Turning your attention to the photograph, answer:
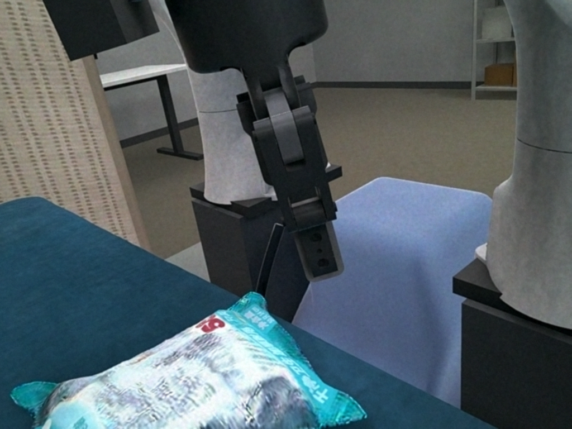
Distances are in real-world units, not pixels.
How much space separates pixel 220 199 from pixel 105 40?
0.544 m

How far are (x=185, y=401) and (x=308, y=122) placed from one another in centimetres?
22.0

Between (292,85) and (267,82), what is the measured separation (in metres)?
0.012

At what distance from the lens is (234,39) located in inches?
8.17

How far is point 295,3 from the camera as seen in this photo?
208 millimetres

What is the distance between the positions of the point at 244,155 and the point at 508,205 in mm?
398

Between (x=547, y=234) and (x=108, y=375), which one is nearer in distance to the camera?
(x=108, y=375)

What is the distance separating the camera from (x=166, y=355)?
0.364 meters

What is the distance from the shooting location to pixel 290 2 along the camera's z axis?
0.207 metres

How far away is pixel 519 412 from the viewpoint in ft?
1.452

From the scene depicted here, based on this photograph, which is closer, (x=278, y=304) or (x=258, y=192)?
(x=258, y=192)

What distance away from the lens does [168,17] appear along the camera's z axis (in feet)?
2.170

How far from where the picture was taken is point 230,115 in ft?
2.259

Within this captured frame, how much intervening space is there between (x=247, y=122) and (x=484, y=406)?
0.400m

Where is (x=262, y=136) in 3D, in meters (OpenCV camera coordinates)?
(-0.010, -0.032, 0.194)

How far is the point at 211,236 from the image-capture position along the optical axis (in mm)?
800

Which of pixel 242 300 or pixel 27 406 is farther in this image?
pixel 242 300

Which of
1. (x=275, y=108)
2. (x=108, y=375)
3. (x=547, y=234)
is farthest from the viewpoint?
(x=547, y=234)

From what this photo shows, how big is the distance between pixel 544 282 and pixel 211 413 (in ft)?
0.913

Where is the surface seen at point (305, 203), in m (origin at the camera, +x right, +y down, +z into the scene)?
(0.009, -0.006, 0.229)

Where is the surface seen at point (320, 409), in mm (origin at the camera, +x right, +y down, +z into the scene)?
(24, 134, 324)

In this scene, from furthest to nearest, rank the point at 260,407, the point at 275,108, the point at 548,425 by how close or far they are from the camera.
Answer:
the point at 548,425
the point at 260,407
the point at 275,108

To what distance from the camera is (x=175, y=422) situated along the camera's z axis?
0.307m
